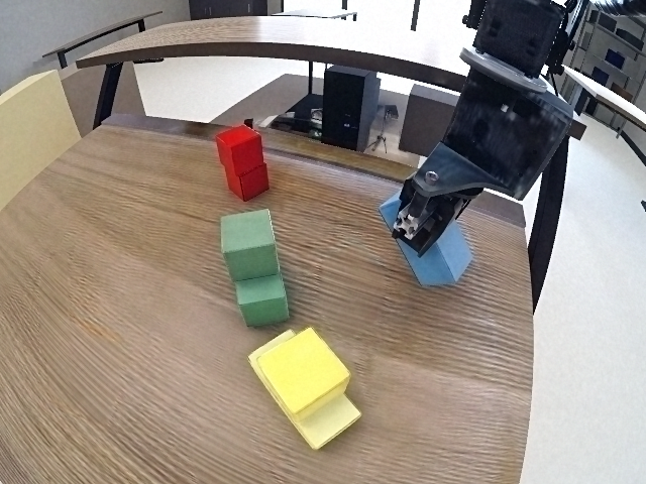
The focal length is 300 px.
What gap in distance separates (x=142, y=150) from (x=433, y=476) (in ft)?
1.43

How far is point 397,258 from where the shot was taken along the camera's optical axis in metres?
0.23

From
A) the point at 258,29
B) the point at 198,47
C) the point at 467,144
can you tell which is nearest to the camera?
the point at 467,144

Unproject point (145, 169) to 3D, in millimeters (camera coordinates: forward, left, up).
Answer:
(303, 205, 83)

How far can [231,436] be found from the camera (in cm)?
14.2

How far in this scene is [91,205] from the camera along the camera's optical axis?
26.3 centimetres

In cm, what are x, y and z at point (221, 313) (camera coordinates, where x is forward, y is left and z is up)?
(19.5, 6.9, -4.8)

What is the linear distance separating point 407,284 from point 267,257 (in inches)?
4.22

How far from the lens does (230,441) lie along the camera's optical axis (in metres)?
0.14

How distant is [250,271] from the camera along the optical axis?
6.83 inches

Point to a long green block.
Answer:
(262, 299)

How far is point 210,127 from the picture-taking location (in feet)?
1.17

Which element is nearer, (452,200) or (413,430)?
(452,200)

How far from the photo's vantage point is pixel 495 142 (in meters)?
0.11

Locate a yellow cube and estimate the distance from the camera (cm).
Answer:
(299, 359), 11.9 cm

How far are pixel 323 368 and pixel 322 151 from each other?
25.2 cm

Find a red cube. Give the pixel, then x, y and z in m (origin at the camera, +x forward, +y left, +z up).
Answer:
[233,146], at (0.224, 0.070, 0.075)

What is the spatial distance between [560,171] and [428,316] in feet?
0.65

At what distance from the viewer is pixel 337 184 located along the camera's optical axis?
29.1cm

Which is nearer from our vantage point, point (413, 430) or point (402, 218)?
point (402, 218)
